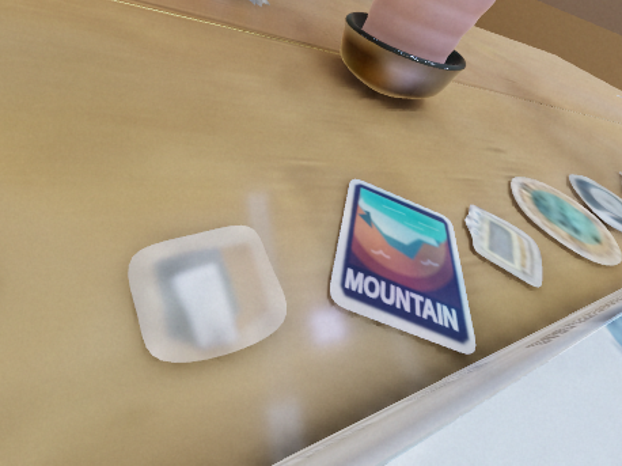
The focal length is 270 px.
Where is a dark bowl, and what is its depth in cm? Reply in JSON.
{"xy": [389, 68], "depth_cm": 17.1}
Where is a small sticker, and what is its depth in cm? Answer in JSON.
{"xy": [512, 249], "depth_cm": 12.2}
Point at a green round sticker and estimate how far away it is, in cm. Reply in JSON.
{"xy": [549, 208], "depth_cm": 15.7}
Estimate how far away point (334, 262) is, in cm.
9.0
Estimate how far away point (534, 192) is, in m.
0.166
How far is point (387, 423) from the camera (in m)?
0.046
